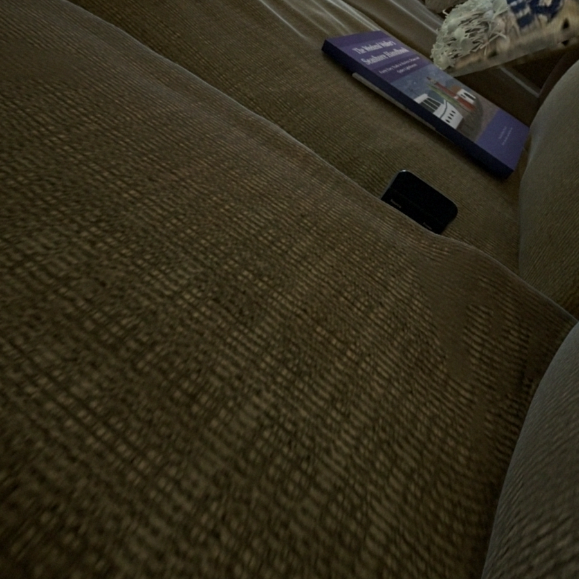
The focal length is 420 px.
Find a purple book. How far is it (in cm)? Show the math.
Pixel: (386, 65)
Opposite edges: (342, 36), (520, 155)
Size in pixels = sqrt((520 - 342)^2 + (155 - 36)^2) = 214 px
Real size ≈ 22.9 cm
Distance = focal length * real size / size in pixels = 420 * 22.9 / 214 = 44.9 cm
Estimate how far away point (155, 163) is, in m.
0.184
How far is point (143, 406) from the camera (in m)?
0.119
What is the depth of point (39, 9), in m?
0.252
